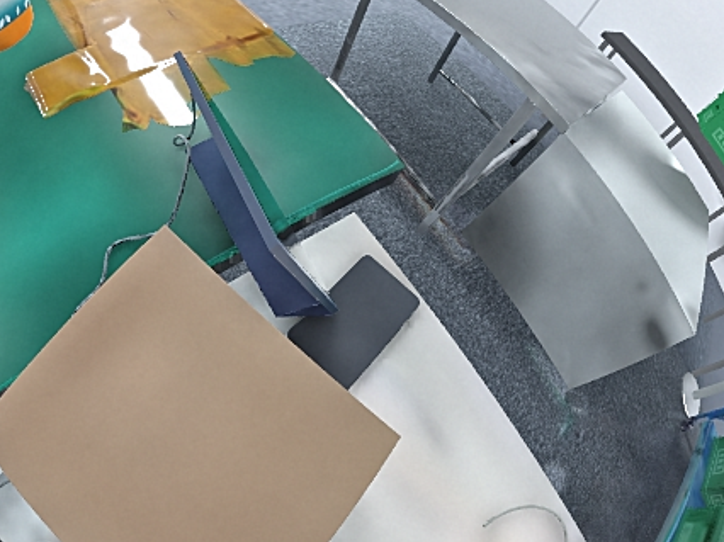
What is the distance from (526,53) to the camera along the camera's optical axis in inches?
38.89

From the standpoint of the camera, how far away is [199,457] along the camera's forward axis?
0.211 metres

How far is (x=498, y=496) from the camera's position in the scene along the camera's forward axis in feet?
1.350

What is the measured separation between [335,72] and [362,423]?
1440 millimetres

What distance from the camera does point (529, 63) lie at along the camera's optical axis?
960 millimetres

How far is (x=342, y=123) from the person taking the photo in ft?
1.766

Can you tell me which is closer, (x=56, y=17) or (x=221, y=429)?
(x=221, y=429)

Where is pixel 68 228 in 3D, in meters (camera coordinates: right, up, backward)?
(-0.312, 0.047, -0.338)

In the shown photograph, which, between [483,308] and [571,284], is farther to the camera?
[483,308]

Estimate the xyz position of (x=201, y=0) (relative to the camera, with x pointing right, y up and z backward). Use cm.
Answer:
(-27.8, 51.2, -57.2)

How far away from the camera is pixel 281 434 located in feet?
0.776

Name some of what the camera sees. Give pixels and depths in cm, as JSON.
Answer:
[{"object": "tablet", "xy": [220, 158], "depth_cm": 41.1}, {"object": "cardboard box", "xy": [133, 386], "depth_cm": 21.3}, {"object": "amber sheet", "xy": [123, 4], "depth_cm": 50.9}]

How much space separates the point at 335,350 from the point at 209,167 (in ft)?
0.816

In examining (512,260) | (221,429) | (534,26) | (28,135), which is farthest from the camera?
(512,260)

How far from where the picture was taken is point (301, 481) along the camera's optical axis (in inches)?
8.98

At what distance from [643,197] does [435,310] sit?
2.923ft

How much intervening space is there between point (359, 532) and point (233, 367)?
243 mm

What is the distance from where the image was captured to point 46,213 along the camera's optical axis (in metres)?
0.333
